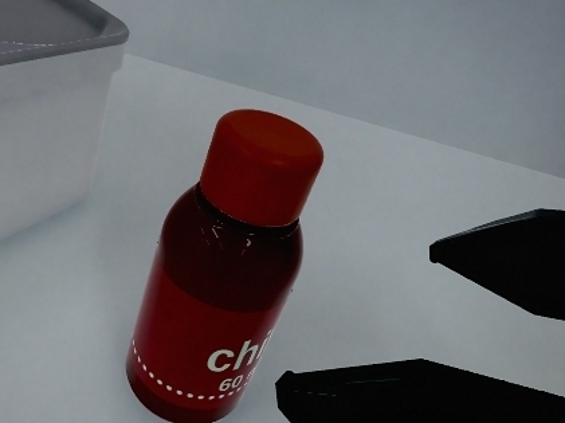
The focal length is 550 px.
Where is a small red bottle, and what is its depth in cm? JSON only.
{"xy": [203, 324], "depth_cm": 15.3}
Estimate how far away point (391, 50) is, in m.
0.46
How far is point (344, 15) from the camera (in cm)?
44.8
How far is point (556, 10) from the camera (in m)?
0.44
